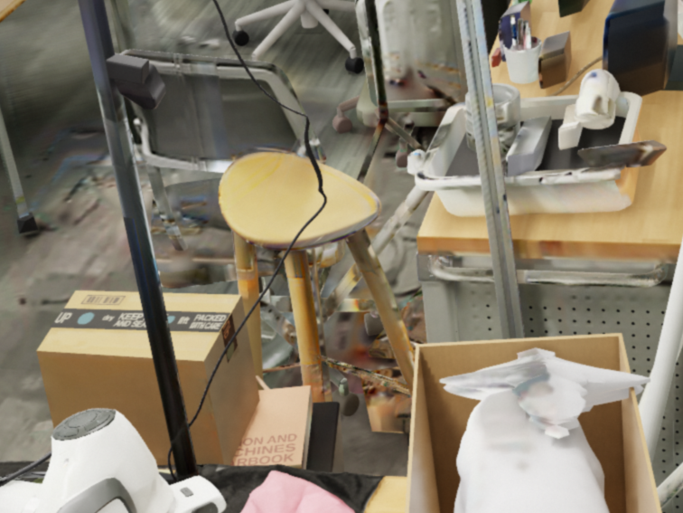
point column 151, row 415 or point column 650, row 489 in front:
point column 650, row 489
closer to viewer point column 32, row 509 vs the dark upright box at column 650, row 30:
point column 32, row 509
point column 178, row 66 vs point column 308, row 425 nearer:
point column 308, row 425
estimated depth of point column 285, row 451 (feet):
8.9
